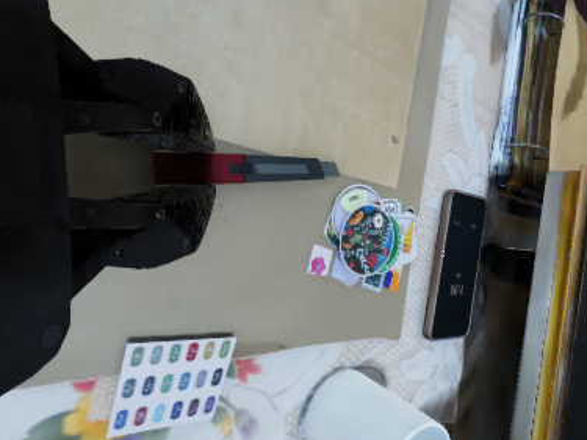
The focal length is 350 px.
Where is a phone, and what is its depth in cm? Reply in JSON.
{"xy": [450, 246], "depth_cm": 35.9}
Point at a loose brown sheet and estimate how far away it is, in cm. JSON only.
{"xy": [576, 133], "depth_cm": 47.2}
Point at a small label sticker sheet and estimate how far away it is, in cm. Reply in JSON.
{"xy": [149, 385], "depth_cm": 20.2}
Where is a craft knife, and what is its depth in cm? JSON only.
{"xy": [171, 168], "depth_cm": 18.5}
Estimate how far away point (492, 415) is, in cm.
47.2
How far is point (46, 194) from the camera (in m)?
0.067
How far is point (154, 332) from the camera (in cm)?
20.5
